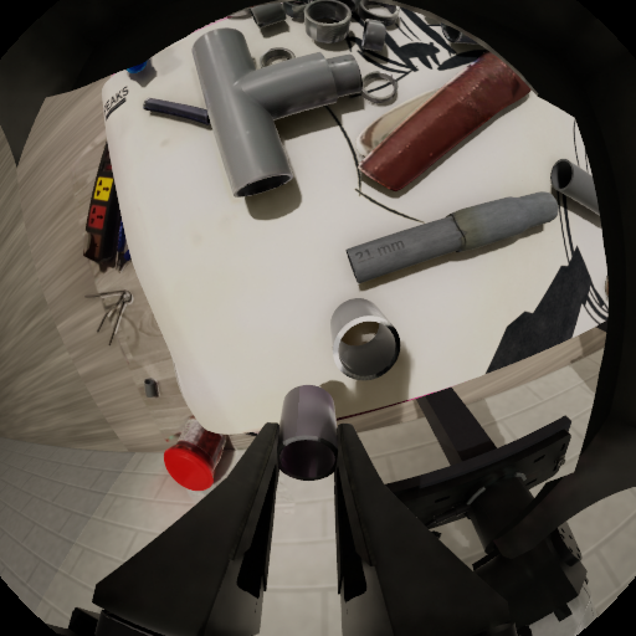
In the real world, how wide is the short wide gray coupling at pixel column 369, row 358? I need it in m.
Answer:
~0.03 m.
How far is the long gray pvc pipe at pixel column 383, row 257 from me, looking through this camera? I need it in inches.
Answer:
~6 in.
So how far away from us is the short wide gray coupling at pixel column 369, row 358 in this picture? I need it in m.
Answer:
~0.16 m.
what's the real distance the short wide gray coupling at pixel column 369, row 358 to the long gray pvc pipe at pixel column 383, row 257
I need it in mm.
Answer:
~58 mm.
